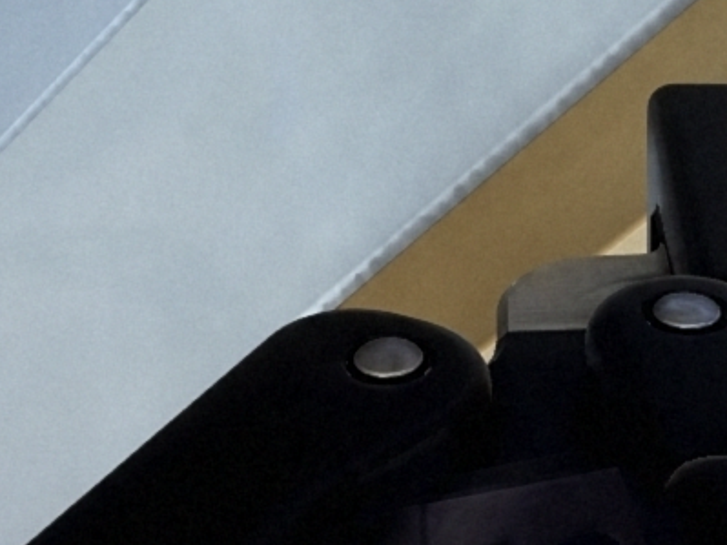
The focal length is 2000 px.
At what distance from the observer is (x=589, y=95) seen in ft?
1.186

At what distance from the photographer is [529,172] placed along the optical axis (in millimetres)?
367

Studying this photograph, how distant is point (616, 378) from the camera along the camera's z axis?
0.380 feet

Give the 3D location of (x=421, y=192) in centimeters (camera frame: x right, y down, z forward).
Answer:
(1.2, -1.6, 39.7)

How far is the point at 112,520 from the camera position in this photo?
0.343ft

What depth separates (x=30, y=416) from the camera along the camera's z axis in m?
0.488

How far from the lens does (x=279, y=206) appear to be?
17.18 inches

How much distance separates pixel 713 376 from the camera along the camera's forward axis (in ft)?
0.376

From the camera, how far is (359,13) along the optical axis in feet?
1.448

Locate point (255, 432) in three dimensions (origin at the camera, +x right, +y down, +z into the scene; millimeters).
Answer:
(-6, 9, 112)

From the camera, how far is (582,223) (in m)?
0.349

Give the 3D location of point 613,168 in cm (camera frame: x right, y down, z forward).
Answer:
(4.4, -1.8, 34.9)
